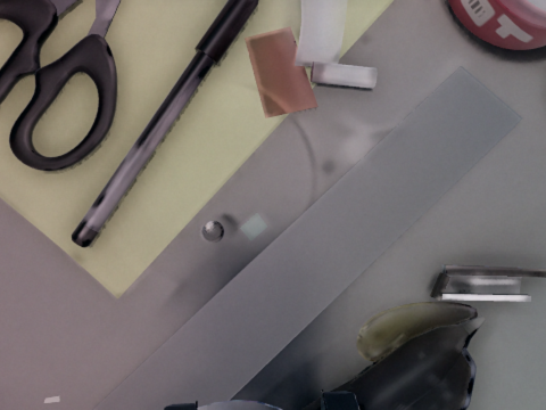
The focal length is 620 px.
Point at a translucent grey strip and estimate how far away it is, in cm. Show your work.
Position in the image: (348, 237)
Endpoints: (280, 234), (337, 295)
Apparent size = √((337 − 280)² + (295 − 234)²) = 83 px
True size ≈ 3.4 cm
Depth = focal length × true size / apparent size = 620 × 3.4 / 83 = 25.4 cm
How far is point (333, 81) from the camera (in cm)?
24.3
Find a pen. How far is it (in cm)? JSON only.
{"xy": [154, 129], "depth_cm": 23.3}
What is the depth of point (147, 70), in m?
0.240
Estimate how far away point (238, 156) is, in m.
0.244
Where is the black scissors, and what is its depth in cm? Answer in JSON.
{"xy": [80, 59], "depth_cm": 23.2}
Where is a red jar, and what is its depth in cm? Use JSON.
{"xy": [495, 31], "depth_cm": 24.0}
